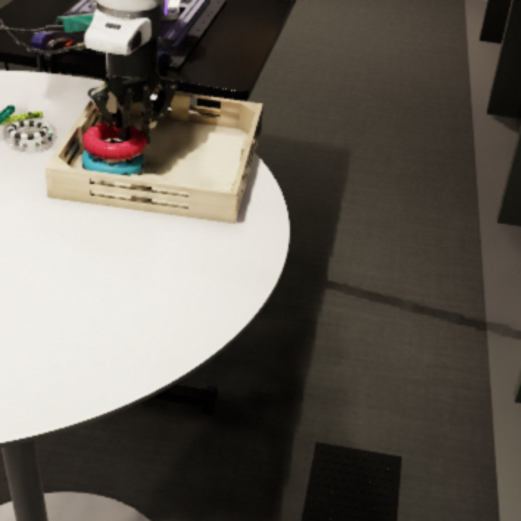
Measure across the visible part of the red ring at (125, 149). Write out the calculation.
Physical size ≈ 9.4 cm
Opposite edges: (82, 141), (145, 144)
Size in pixels = √((145 − 82)² + (144 − 141)²) = 63 px
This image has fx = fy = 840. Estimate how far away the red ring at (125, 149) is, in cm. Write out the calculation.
Depth = focal length × physical size ÷ size in pixels = 840 × 9.4 ÷ 63 = 125.3 cm
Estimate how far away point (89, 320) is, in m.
1.050
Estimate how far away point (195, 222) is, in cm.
124.6
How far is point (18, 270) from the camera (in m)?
1.110
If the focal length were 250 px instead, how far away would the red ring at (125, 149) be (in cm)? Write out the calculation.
Depth = focal length × physical size ÷ size in pixels = 250 × 9.4 ÷ 63 = 37.3 cm
